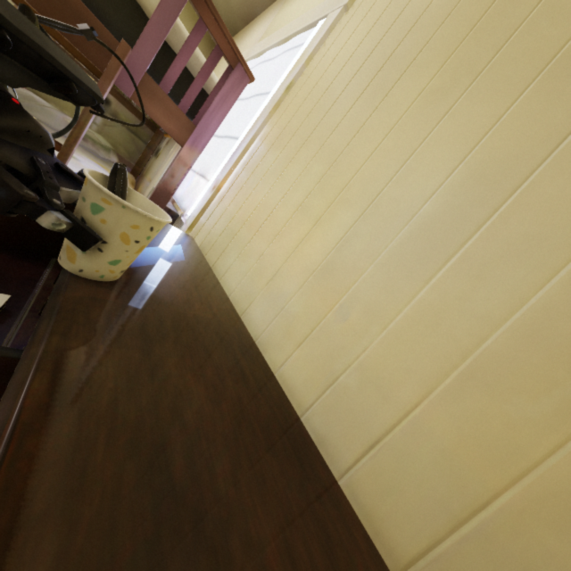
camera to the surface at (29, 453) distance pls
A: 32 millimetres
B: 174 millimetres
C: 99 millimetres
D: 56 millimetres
C
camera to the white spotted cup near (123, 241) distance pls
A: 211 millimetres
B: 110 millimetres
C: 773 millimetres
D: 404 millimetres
A
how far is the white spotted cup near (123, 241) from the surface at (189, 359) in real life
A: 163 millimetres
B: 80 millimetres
A
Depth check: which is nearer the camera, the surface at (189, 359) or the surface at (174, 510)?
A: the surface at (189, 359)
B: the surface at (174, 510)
B
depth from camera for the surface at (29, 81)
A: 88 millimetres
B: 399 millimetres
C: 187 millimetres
C
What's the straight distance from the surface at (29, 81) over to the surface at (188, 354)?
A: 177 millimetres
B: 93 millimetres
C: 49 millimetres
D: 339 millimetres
D
